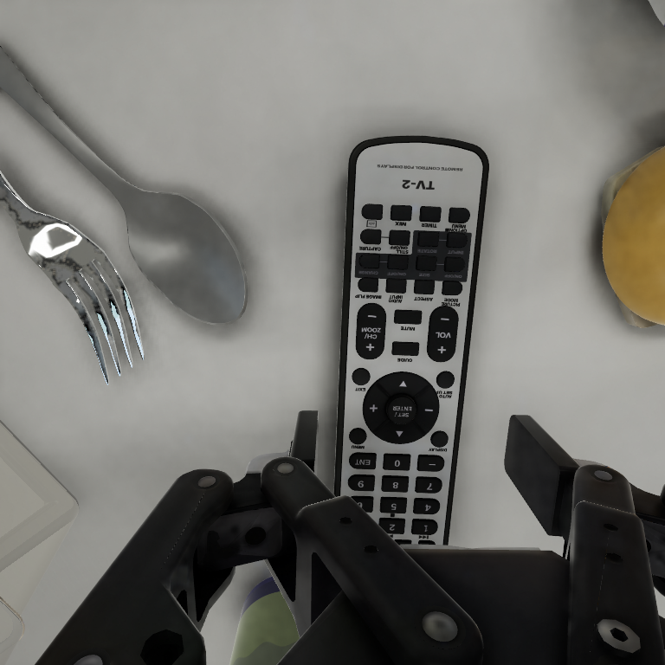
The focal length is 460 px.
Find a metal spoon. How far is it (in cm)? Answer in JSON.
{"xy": [195, 280], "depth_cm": 18.2}
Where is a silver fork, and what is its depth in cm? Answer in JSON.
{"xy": [47, 242], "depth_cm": 18.0}
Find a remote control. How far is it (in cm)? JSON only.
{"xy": [401, 426], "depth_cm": 18.2}
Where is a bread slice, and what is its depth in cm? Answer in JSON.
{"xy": [617, 182], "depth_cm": 17.5}
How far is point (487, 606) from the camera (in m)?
0.077
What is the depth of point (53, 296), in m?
0.192
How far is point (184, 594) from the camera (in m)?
0.088
